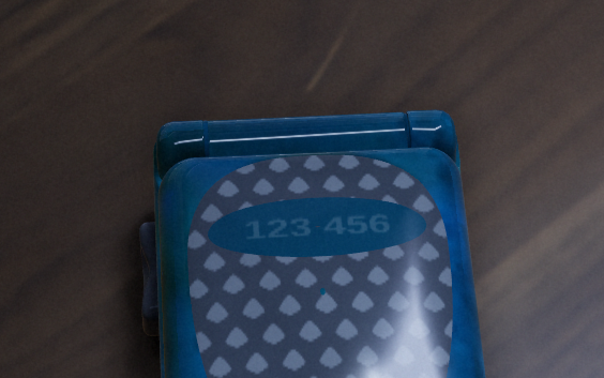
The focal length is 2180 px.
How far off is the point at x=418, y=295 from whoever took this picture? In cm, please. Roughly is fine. 34
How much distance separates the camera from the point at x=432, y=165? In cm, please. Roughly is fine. 36
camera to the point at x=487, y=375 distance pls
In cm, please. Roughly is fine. 37
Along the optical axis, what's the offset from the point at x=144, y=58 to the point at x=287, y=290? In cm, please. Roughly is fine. -6
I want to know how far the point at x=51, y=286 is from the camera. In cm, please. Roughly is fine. 38
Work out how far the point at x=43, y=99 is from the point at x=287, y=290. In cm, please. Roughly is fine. 8
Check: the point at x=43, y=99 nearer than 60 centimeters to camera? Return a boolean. true
